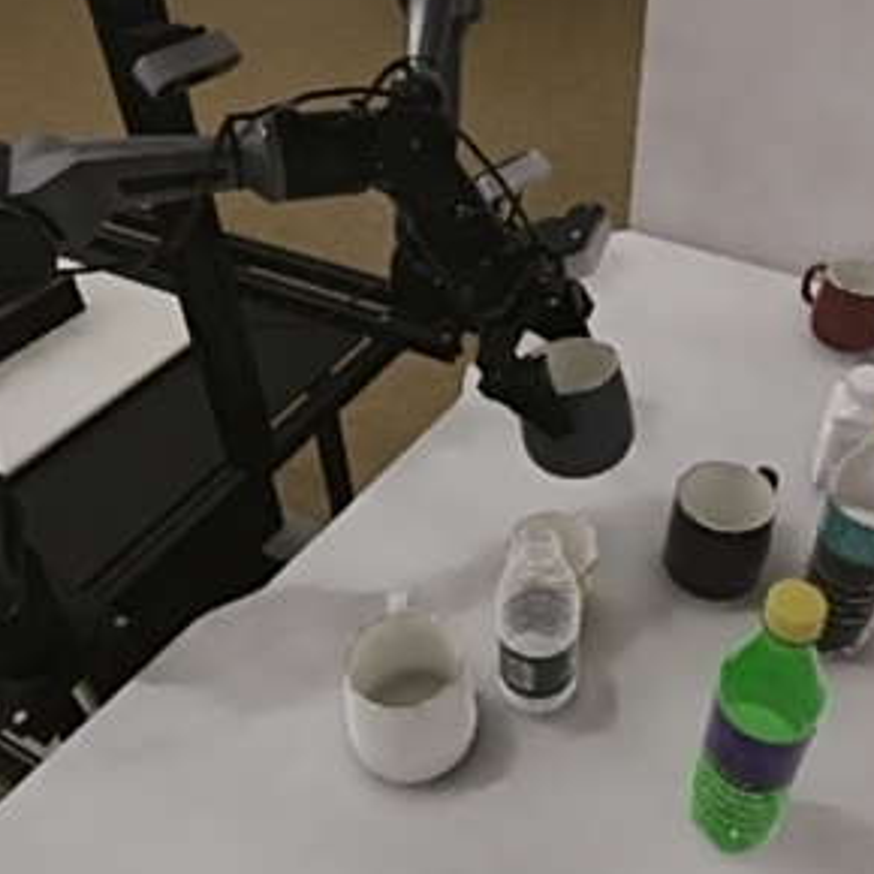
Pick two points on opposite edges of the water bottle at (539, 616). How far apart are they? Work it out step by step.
Real span ~ 5.7 cm
Edge pixels: (497, 616), (578, 616)
Apparent span = 578 - 497 = 81 px
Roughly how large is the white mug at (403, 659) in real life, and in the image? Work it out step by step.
Real span ~ 13.3 cm
Edge pixels: (394, 594), (420, 780)
Apparent span = sqrt((420 - 394)**2 + (780 - 594)**2) = 188 px
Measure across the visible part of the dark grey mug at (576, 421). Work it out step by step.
Real span ~ 11.5 cm
Edge pixels: (559, 341), (589, 478)
Apparent span = sqrt((589 - 559)**2 + (478 - 341)**2) = 140 px
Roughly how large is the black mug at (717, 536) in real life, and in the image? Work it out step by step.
Real span ~ 12.1 cm
Edge pixels: (707, 599), (730, 461)
Apparent span = sqrt((730 - 707)**2 + (599 - 461)**2) = 140 px
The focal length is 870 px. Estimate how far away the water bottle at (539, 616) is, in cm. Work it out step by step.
Distance from the camera = focal length * real span / apparent span = 870 * 5.7 / 81 = 61.2 cm
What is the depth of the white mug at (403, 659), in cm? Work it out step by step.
Distance from the camera = focal length * real span / apparent span = 870 * 13.3 / 188 = 61.5 cm
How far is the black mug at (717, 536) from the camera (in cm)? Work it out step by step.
Distance from the camera = focal length * real span / apparent span = 870 * 12.1 / 140 = 75.2 cm
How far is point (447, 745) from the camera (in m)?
0.62
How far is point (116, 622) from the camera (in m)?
0.77
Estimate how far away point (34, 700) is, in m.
0.71
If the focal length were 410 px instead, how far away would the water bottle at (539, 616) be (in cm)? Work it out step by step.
Distance from the camera = focal length * real span / apparent span = 410 * 5.7 / 81 = 28.9 cm
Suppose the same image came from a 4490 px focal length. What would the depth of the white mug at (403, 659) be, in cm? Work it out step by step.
Distance from the camera = focal length * real span / apparent span = 4490 * 13.3 / 188 = 317.6 cm
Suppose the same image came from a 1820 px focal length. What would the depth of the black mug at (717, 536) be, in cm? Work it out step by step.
Distance from the camera = focal length * real span / apparent span = 1820 * 12.1 / 140 = 157.3 cm
